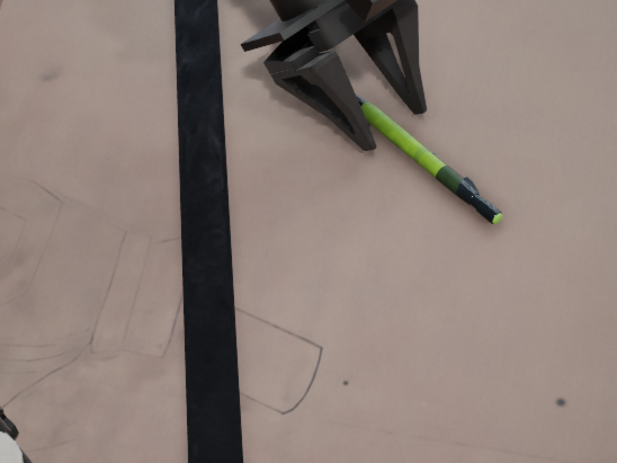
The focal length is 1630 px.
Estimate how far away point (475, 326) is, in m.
0.983
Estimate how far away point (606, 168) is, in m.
1.054
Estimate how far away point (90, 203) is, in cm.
107.8
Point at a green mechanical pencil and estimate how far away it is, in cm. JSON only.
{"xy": [382, 122], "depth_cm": 108.5}
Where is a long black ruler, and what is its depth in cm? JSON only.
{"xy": [207, 423], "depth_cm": 95.4}
